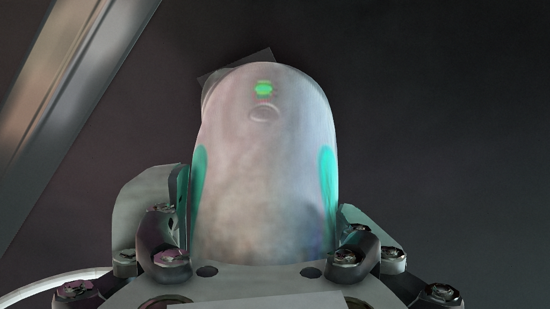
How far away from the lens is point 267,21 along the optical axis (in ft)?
0.752

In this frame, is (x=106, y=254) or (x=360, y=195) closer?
(x=360, y=195)

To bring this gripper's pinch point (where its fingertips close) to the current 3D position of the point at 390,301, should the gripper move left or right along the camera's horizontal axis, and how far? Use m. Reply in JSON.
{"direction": "right", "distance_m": 0.030}

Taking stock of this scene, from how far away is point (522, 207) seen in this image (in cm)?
29.5

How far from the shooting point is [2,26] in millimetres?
231

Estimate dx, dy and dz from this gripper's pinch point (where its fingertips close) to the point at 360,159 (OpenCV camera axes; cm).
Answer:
(5.0, -2.3, 6.5)

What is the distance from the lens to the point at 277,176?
152 millimetres

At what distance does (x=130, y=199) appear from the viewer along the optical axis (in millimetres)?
158

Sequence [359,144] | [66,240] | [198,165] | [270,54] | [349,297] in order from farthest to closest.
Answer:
1. [66,240]
2. [359,144]
3. [270,54]
4. [198,165]
5. [349,297]

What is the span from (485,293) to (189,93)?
0.780ft

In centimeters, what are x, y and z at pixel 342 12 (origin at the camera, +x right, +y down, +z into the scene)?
(3.0, -6.4, 22.7)

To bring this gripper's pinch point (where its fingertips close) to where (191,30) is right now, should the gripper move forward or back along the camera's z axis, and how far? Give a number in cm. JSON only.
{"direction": "forward", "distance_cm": 2.2}

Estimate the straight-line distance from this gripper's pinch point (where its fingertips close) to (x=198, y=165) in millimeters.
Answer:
45

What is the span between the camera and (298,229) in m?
0.152

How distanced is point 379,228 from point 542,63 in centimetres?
13.2

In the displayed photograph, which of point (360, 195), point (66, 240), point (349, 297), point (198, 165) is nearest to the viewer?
point (349, 297)

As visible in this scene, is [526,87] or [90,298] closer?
[90,298]

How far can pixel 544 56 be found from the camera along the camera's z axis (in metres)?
0.239

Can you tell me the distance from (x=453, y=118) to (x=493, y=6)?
0.059m

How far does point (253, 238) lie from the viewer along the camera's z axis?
0.493 feet

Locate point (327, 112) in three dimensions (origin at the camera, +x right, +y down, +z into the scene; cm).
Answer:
(2.1, -1.6, 19.9)

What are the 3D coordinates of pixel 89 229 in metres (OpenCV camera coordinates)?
(-0.112, 0.045, 0.305)

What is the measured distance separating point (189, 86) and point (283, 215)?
0.120m

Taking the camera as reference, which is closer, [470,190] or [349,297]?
[349,297]

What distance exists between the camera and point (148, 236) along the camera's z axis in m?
0.131

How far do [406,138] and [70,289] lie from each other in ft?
0.617

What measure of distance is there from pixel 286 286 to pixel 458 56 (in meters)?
0.166
